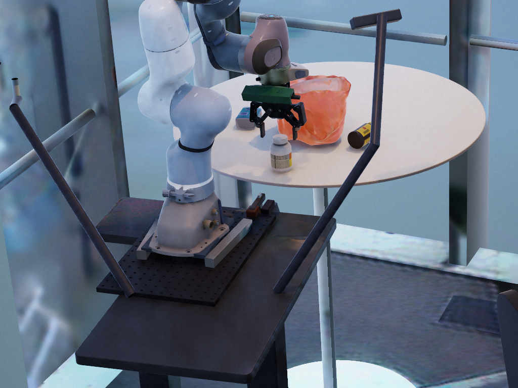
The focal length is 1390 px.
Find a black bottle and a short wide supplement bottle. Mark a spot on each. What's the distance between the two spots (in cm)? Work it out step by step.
Black bottle: pixel (358, 137), depth ≈ 382.3 cm
Short wide supplement bottle: pixel (282, 162), depth ≈ 373.0 cm
Gap in the image plane ≈ 22.3 cm
Depth gap = 382.3 − 373.0 = 9.3 cm
Distance = √(gap in the image plane² + depth gap²) = √(22.3² + 9.3²) = 24.2 cm
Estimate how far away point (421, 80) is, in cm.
428.2
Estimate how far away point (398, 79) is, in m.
4.30
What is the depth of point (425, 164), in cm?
373.4
